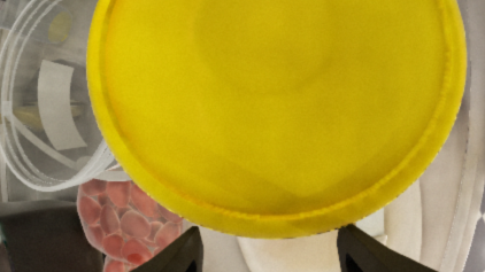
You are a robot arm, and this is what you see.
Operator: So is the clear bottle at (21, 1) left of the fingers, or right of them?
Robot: left
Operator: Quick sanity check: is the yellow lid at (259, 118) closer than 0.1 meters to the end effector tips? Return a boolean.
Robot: True
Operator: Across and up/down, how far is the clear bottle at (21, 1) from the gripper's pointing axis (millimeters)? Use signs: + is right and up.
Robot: (-309, 179)
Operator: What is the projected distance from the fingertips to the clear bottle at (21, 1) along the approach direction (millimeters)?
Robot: 196
